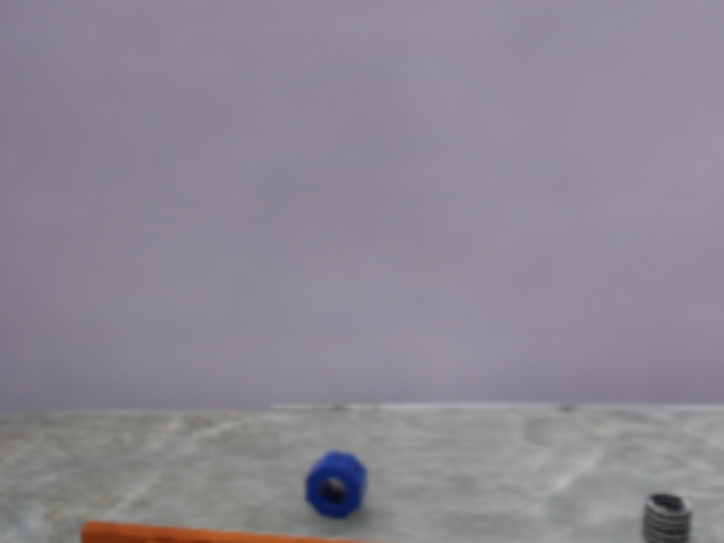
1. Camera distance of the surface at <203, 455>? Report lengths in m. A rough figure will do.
0.71 m
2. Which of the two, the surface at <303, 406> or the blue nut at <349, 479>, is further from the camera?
The surface at <303, 406>
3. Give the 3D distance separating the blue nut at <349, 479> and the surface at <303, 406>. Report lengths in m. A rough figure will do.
0.22 m
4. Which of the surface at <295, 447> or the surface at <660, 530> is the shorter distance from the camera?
The surface at <660, 530>
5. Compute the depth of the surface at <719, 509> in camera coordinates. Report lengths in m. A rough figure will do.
0.67 m
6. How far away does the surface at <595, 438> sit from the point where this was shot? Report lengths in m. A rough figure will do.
0.77 m
